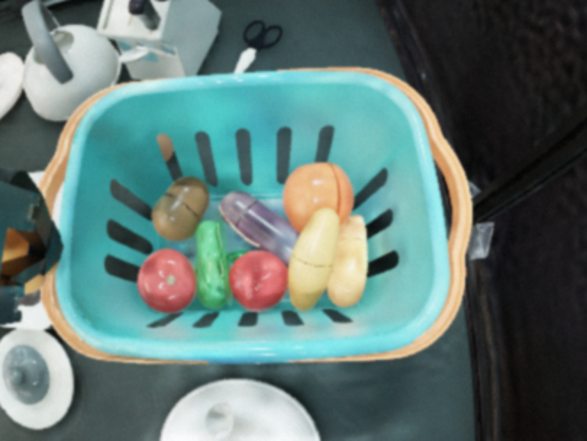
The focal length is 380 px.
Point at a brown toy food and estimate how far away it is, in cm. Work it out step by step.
Pixel: (192, 199)
Edges: (165, 237), (195, 177)
Size in the image = √((195 − 165)² + (237 − 177)²) = 67 px
True size ≈ 5.7 cm
Depth = focal length × true size / size in the image = 380 × 5.7 / 67 = 32.3 cm
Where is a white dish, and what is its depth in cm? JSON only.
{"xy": [36, 419], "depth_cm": 30.2}
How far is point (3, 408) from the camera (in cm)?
30.3
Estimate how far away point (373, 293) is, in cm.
27.8
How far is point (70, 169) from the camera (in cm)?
23.4
